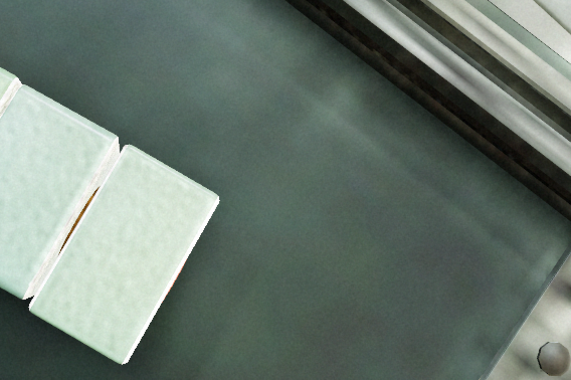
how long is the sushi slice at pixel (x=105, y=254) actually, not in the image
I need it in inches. approx. 1.4 in
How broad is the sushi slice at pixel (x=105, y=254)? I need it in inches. approx. 0.8 in
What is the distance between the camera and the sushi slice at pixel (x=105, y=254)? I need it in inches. approx. 4.8 in
